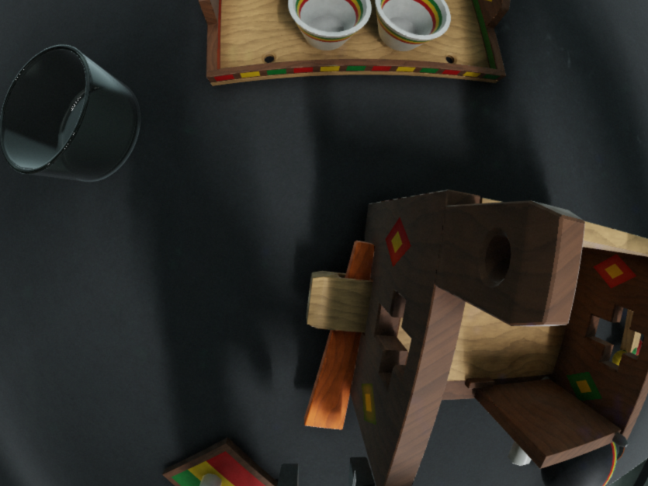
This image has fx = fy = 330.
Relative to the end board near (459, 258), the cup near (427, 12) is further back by 0.076 m.
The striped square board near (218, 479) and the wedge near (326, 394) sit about 0.108 m from each other.
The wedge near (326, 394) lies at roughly 0.154 m from the camera.
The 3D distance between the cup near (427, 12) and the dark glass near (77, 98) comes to 0.212 m.
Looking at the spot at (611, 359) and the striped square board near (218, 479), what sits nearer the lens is the striped square board near (218, 479).
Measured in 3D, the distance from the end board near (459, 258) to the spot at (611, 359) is 0.279 m.
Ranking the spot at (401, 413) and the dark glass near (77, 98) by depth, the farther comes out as the dark glass near (77, 98).
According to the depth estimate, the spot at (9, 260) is 0.160 m from the camera.
